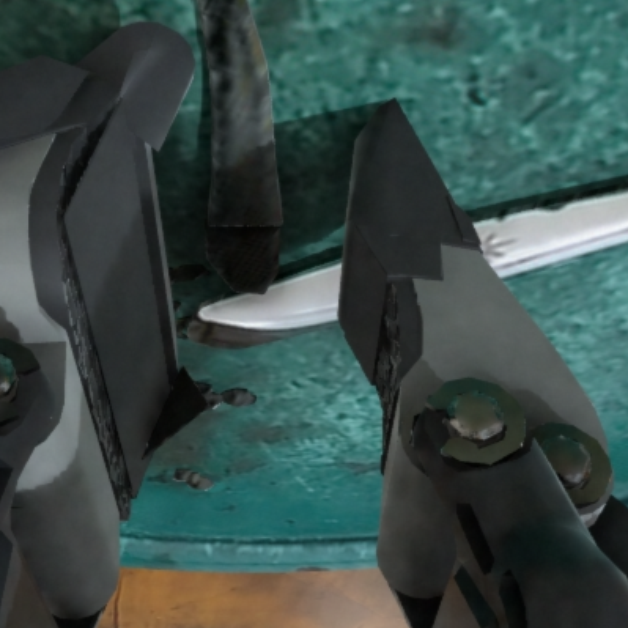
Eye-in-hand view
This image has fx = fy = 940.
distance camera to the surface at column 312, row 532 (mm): 218
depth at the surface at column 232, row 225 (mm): 132
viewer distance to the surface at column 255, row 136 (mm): 121
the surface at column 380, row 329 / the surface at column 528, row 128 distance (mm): 37
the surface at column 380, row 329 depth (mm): 112
